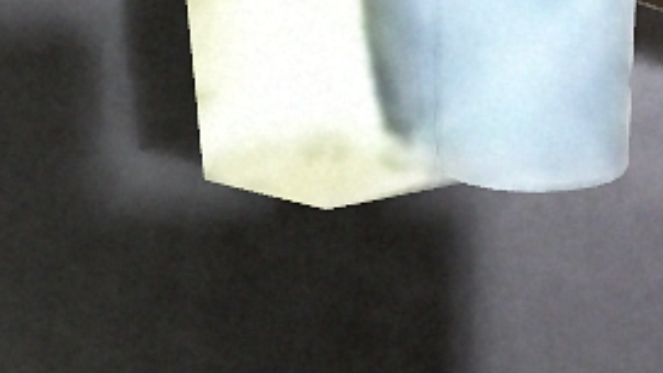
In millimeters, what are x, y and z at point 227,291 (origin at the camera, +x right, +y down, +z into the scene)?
(-21, 22, 271)

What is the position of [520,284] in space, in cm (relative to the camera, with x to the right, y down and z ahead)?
(3.9, 2.0, 26.9)

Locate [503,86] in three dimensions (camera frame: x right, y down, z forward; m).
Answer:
(0.016, -0.009, 0.123)

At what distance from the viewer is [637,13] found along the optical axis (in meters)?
0.252

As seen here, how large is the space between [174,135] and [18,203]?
35mm

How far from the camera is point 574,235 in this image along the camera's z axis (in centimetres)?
26.5

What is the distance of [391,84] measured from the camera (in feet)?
0.456

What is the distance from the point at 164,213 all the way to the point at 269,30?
0.134 m

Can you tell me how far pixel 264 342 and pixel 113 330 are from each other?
3.2 cm

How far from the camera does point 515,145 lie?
12.4 centimetres

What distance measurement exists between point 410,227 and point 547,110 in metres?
0.144

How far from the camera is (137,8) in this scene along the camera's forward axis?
255 millimetres

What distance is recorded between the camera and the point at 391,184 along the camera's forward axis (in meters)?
0.142

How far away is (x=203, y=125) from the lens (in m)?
0.141

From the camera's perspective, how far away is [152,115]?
26.1 cm

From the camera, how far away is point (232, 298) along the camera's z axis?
0.271 meters

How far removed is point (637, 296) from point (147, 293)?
10.2cm

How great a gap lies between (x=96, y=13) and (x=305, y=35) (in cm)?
12.7
